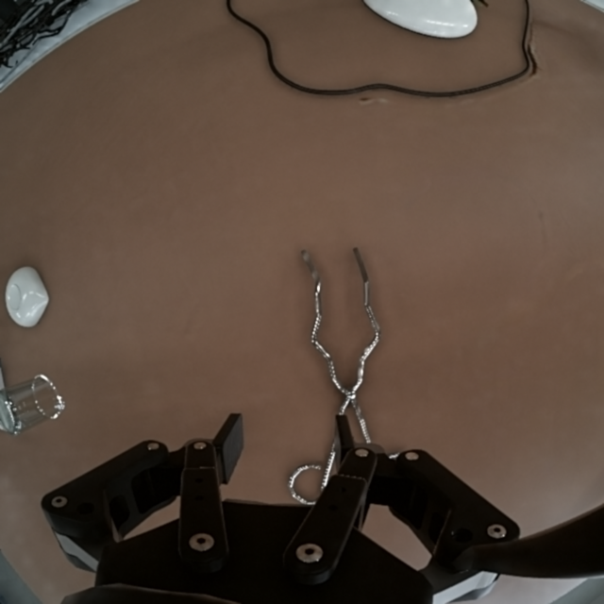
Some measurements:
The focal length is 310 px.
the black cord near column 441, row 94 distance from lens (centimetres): 23
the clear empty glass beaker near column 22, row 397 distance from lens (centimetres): 21
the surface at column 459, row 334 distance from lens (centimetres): 24
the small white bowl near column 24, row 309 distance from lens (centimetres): 23
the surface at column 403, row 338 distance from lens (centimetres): 24
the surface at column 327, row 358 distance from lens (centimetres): 23
